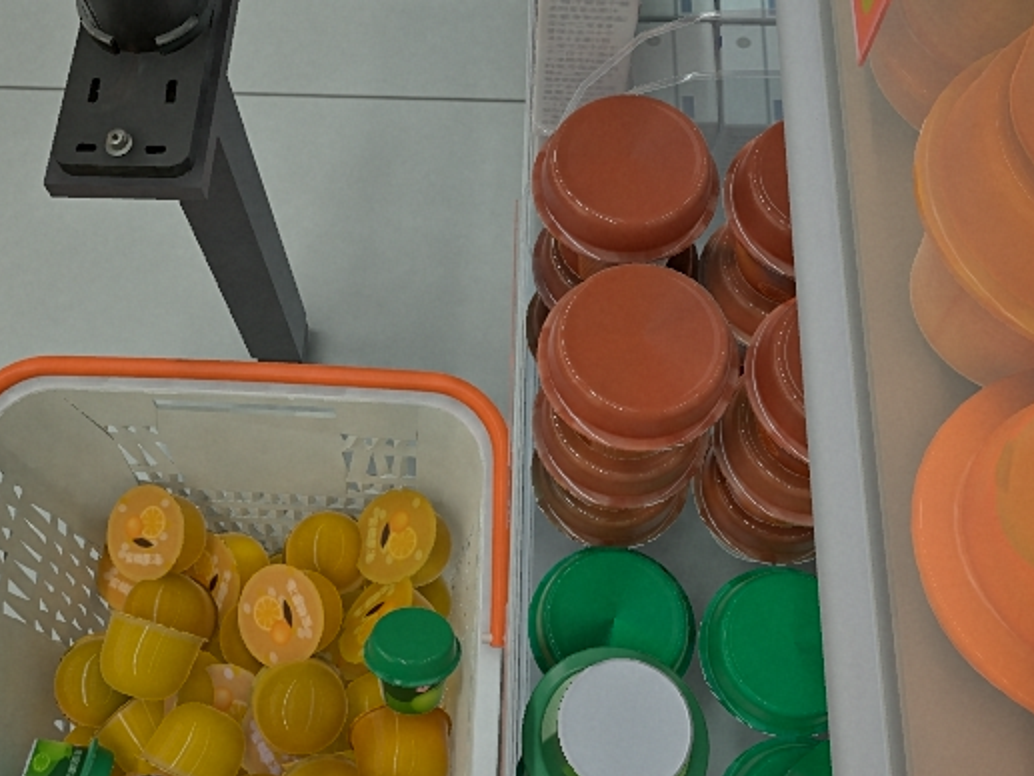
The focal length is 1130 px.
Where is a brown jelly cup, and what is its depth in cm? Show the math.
Position in the image: (635, 147)
Edge pixels: (544, 225), (706, 144)
Apparent size = √((706 − 544)² + (225 − 144)²) = 181 px
Actual size ≈ 5.6 cm
Depth = focal length × actual size ÷ apparent size = 1130 × 5.6 ÷ 181 = 35.0 cm
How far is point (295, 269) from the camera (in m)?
1.00
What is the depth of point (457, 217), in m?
1.01
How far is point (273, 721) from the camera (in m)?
0.69
